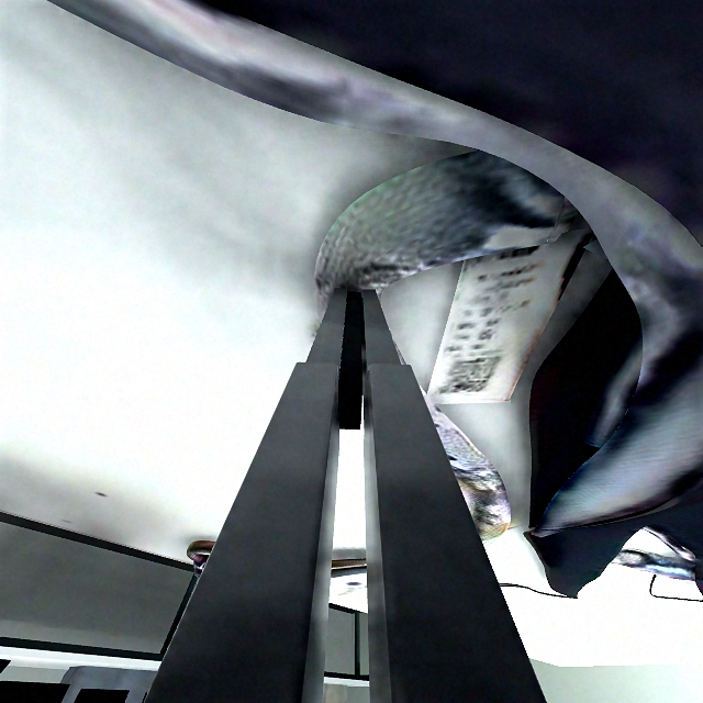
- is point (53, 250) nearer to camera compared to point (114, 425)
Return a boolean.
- True
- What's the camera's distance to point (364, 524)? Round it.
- Roughly 8 in from the viewpoint.
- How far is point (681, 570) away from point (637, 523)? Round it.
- roughly 8 in
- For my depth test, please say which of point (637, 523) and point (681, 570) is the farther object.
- Point (681, 570) is further away.
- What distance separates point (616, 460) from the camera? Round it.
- I'd say 3 in.
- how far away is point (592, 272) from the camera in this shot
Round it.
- Maybe 3 in.
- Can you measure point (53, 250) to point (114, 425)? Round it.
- It comes to 4 in.
